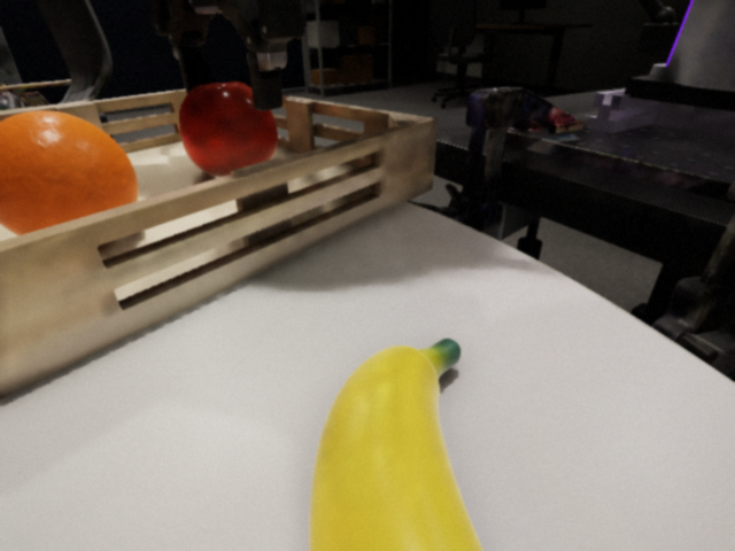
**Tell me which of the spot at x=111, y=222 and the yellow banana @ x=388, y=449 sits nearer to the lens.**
the yellow banana @ x=388, y=449

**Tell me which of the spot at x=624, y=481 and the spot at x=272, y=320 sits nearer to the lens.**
the spot at x=624, y=481

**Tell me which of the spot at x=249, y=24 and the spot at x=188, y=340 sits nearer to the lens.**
the spot at x=188, y=340

